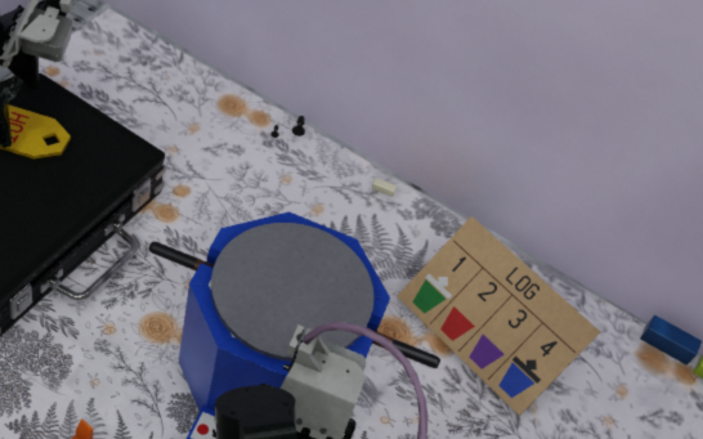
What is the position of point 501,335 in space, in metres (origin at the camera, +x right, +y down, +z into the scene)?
(0.169, 0.131, 1.146)

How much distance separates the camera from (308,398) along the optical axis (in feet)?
2.554

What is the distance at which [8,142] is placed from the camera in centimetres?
109.8

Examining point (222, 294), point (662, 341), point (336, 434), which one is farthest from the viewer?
point (662, 341)

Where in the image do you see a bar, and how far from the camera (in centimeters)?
(174, 258), 100.3 centimeters

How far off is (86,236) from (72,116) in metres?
0.168

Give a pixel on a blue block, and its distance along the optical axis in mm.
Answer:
(686, 348), 1207 mm

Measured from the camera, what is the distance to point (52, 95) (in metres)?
1.200

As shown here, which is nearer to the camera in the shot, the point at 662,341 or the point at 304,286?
the point at 304,286

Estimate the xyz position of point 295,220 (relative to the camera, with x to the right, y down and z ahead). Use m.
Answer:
(-0.058, 0.001, 1.043)

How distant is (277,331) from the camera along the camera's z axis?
0.945 metres

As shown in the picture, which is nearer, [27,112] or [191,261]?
[191,261]

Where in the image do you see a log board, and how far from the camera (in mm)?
(537,345), 1132 mm

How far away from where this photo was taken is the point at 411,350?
99.0 cm

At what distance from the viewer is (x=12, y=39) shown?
992mm

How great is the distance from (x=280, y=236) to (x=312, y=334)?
281mm

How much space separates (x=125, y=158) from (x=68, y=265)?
0.142m

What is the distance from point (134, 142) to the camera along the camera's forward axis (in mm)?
1180

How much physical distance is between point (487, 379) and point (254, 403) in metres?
0.491

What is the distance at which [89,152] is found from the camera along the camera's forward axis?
3.796ft
